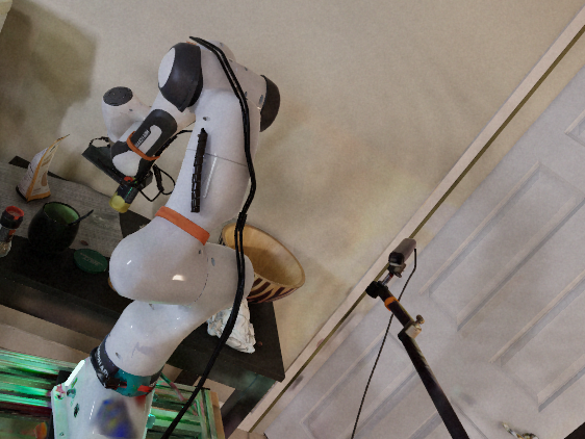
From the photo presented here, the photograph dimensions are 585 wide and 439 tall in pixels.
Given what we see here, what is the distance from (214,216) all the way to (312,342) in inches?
51.29

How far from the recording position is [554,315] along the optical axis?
1.54 m

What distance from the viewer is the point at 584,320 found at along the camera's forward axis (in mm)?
1494

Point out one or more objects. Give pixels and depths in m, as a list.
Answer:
- green lid (91, 263): 1.242 m
- dark green mug (49, 229): 1.130 m
- container (2, 233): 1.063 m

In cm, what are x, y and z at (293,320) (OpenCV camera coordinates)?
(0.2, 39.8, 188.6)

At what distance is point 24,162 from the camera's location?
1.45 m

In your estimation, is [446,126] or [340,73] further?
[446,126]

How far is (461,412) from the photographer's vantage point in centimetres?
168.6

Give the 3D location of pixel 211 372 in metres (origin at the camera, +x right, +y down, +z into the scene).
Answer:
(-0.222, 0.422, 1.320)

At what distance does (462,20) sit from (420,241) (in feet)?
2.48

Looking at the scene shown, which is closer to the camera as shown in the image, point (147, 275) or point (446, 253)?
point (147, 275)

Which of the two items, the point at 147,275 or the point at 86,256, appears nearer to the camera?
the point at 147,275

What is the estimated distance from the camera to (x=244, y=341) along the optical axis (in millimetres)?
1314

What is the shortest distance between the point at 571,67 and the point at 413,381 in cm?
119.8

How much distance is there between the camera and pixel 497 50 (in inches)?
58.79

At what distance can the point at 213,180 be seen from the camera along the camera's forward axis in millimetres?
741

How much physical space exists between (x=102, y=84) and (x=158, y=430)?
38.26 inches

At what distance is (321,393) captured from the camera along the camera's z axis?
2.01 metres
